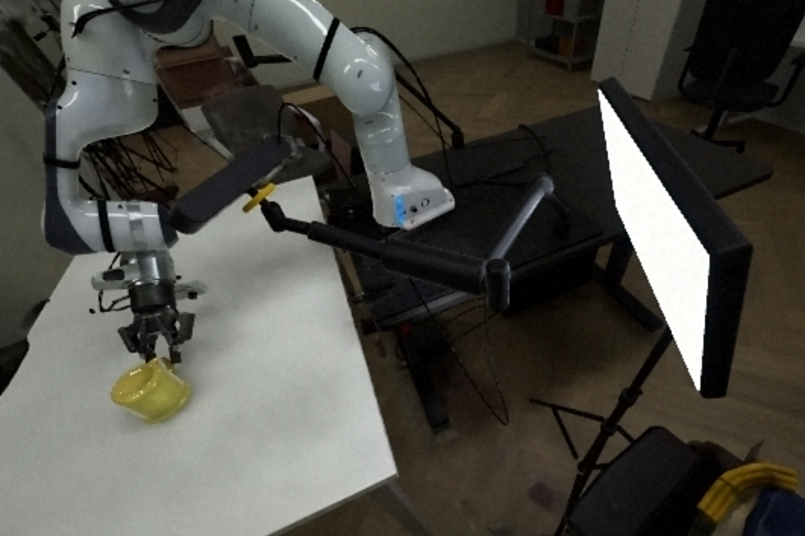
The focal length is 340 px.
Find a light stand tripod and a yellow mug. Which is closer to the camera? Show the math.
Light stand tripod: at (623, 400), depth ≈ 75.6 cm
Yellow mug: at (146, 380), depth ≈ 63.9 cm
Depths: 63.9 < 75.6
Answer: yellow mug
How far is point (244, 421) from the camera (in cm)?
65.3
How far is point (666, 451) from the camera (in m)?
0.618
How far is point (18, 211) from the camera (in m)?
1.601
